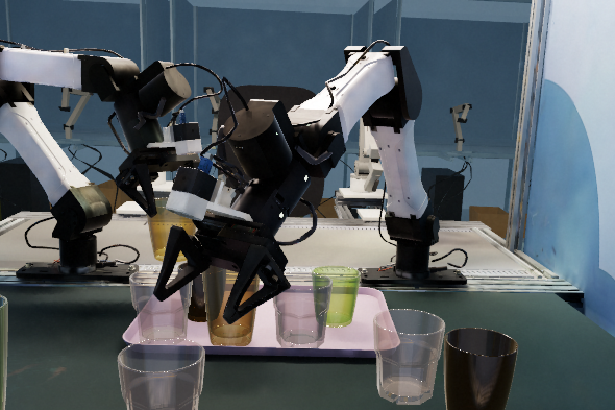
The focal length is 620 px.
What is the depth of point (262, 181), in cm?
70.0
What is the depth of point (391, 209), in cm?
109.4
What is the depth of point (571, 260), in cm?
121.2
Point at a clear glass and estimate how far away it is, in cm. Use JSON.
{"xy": [150, 366], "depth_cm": 64.6}
